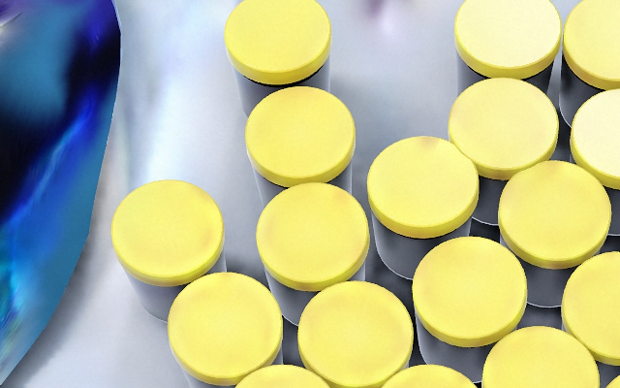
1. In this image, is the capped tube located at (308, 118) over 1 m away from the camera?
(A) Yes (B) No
B
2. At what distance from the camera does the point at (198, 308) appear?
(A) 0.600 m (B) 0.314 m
A
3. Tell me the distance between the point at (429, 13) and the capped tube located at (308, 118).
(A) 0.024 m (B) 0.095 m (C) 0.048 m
B
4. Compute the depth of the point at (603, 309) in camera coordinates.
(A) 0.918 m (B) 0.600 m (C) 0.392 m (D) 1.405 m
B
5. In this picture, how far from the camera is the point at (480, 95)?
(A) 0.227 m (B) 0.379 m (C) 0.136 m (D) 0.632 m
D
